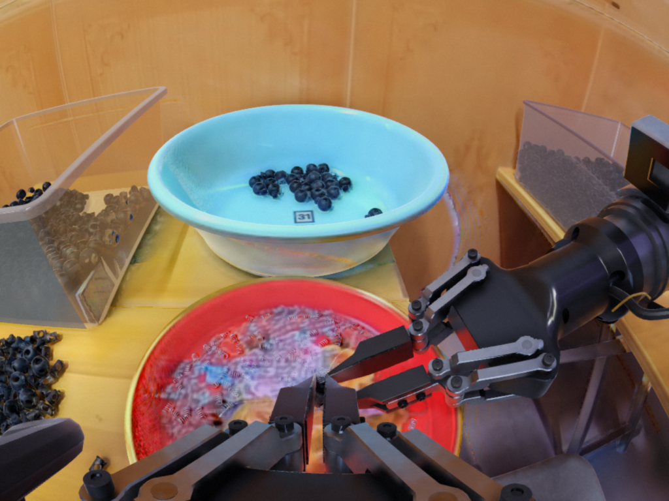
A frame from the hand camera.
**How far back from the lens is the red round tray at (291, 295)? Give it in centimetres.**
29.1 centimetres.

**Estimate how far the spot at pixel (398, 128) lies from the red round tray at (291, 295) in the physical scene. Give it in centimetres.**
25.6 centimetres.

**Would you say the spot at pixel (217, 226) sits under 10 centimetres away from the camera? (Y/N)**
N.

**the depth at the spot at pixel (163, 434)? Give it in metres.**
0.198 metres.

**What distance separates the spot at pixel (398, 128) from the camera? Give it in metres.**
0.415 metres.

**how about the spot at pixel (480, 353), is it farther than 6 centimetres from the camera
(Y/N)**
Y.

